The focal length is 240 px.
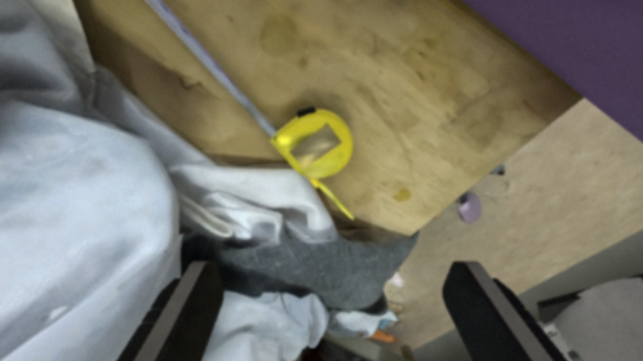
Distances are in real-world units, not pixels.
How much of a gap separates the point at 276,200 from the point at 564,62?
0.816ft

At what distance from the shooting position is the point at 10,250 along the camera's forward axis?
0.105m

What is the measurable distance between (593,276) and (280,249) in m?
1.867

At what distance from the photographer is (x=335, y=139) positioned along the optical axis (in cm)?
19.4

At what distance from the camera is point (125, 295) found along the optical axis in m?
0.110

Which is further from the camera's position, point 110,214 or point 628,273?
point 628,273

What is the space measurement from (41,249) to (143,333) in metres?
0.092

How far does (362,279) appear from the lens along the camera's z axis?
0.275m

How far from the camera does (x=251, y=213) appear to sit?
0.228 m

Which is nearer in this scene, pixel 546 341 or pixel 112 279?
pixel 546 341

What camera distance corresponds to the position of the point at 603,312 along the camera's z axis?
1.036ft

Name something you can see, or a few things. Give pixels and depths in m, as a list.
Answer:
- small pale purple chunk (471, 212): 1.086 m
- dark grey fabric (353, 271): 0.264 m
- yellow tape measure (315, 136): 0.192 m

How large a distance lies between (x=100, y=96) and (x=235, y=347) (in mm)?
219

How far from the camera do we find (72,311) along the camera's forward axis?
0.324 ft

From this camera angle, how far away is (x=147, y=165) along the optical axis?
15.3 cm

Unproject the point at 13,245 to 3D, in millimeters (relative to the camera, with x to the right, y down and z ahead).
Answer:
(-142, 30, 107)

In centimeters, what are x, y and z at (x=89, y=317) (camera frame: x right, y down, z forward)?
(-9.9, 5.9, 10.0)

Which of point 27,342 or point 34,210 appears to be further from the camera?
point 34,210
